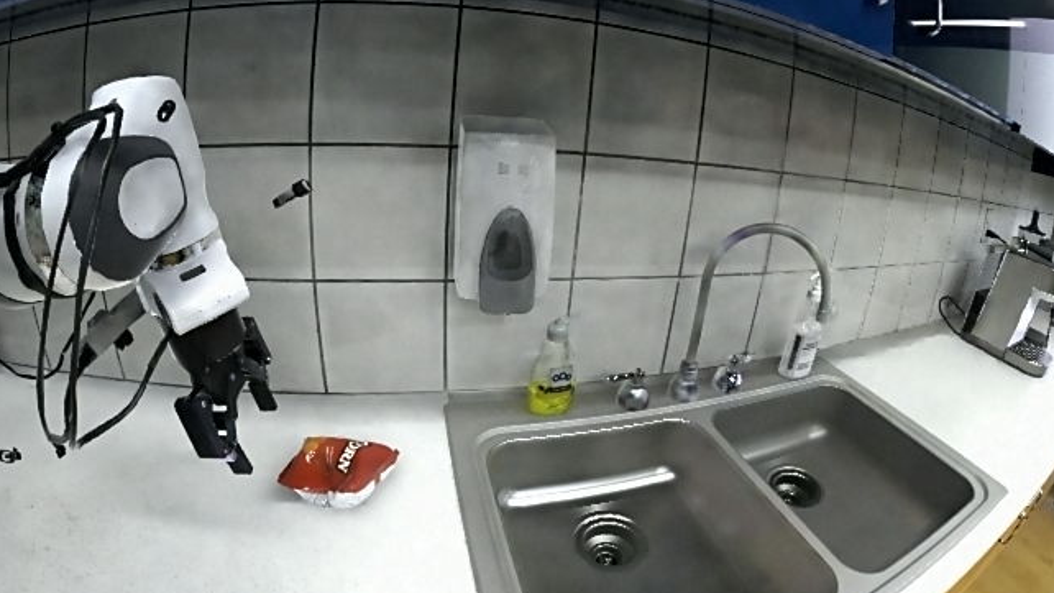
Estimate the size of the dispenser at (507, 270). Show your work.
Real span ≈ 15.1 cm
Endpoints: (507, 206), (507, 321)
Span in the image = 321 − 206 = 115 px
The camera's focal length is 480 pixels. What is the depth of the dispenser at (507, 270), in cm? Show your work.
Depth = focal length × real span ÷ span in the image = 480 × 15.1 ÷ 115 = 63.0 cm
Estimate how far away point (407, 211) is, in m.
0.673
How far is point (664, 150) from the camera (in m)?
0.754
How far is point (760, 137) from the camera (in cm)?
79.7
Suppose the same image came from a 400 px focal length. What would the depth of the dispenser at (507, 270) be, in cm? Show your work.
Depth = focal length × real span ÷ span in the image = 400 × 15.1 ÷ 115 = 52.5 cm
